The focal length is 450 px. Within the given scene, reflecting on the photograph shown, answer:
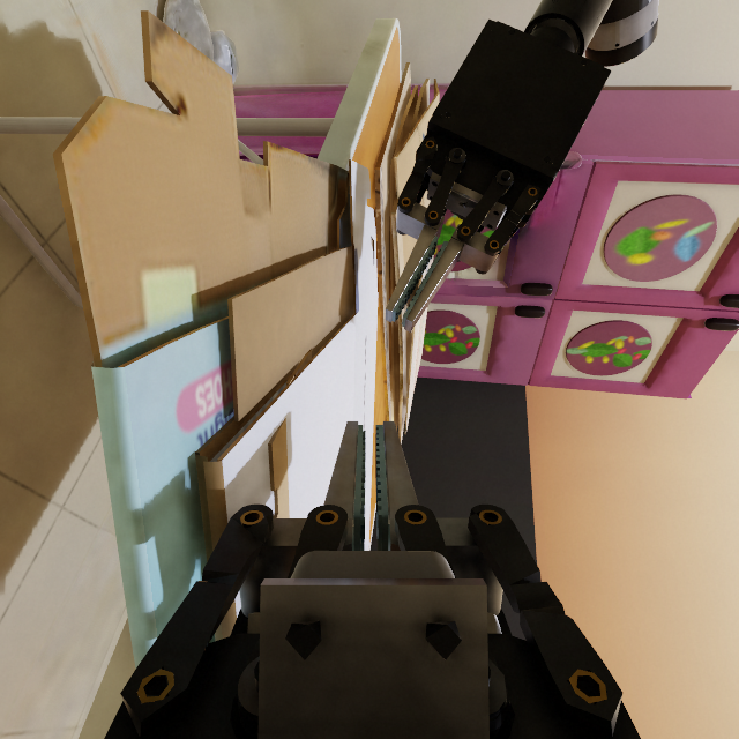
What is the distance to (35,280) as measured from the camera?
886mm

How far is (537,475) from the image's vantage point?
187.5 centimetres

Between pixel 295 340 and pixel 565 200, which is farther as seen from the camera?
pixel 565 200

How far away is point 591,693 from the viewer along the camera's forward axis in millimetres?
79

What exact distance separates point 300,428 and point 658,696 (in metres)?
1.84

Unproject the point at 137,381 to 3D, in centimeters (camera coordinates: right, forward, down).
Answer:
(-5.5, 10.7, 0.3)

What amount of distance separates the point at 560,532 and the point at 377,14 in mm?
1849

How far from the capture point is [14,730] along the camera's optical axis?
92.2cm

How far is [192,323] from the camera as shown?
14.2 cm

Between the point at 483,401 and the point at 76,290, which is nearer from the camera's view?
the point at 76,290

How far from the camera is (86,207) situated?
0.10 m

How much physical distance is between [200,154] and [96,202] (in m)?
0.05

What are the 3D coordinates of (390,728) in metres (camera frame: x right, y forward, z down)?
(0.002, 0.053, 0.042)

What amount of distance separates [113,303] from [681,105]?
159.2 cm

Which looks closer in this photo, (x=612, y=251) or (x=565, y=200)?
(x=565, y=200)

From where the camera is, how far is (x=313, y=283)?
22.7 cm

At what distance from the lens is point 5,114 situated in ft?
2.62
